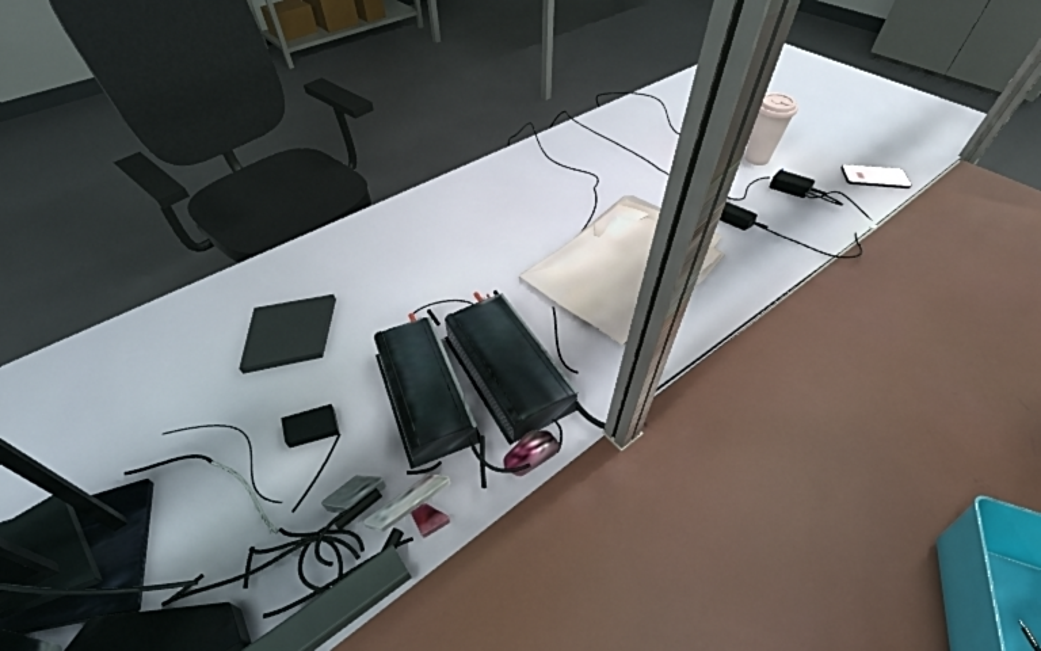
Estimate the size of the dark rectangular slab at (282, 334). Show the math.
Physical size ≈ 14.5 cm
Edges: (245, 341), (330, 326)
Size in the image = sqrt((330 - 245)^2 + (341 - 326)^2) = 86 px
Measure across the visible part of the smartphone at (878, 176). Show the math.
Physical size ≈ 14.9 cm
Edges: (843, 174), (909, 179)
Size in the image = sqrt((909 - 843)^2 + (179 - 174)^2) = 66 px
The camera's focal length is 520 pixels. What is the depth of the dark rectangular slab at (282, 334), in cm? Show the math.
Depth = focal length * physical size / size in the image = 520 * 14.5 / 86 = 87.7 cm
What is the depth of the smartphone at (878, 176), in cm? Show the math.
Depth = focal length * physical size / size in the image = 520 * 14.9 / 66 = 117.4 cm
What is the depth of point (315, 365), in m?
0.895
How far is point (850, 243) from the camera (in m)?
1.086
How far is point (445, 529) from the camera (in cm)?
71.0
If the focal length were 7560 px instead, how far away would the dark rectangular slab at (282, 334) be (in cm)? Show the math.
Depth = focal length * physical size / size in the image = 7560 * 14.5 / 86 = 1274.7 cm
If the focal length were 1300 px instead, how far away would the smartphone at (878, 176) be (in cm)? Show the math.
Depth = focal length * physical size / size in the image = 1300 * 14.9 / 66 = 293.5 cm
